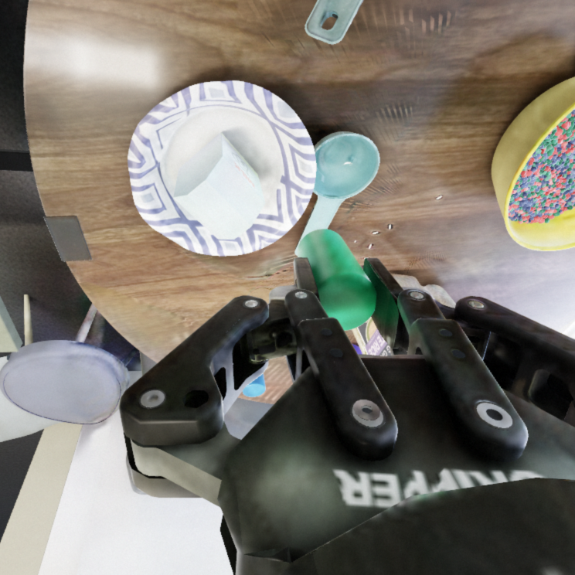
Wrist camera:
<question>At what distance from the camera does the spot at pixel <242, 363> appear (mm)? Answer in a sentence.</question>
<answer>The estimated depth of the spot at pixel <242, 363> from the camera is 125 mm.</answer>
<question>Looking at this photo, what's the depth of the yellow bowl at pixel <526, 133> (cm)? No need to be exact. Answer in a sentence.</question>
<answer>Seen from the camera, the yellow bowl at pixel <526, 133> lies at a depth of 28 cm.</answer>
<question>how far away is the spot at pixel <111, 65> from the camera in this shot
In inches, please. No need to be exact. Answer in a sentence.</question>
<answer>The spot at pixel <111, 65> lies at roughly 9 in from the camera.</answer>
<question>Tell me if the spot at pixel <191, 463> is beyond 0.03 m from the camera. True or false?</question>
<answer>true</answer>
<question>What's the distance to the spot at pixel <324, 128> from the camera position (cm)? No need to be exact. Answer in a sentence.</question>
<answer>The camera is separated from the spot at pixel <324, 128> by 28 cm.</answer>
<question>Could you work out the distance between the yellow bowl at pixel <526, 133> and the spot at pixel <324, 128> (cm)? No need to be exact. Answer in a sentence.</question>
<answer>Between the yellow bowl at pixel <526, 133> and the spot at pixel <324, 128>, the distance is 17 cm.</answer>
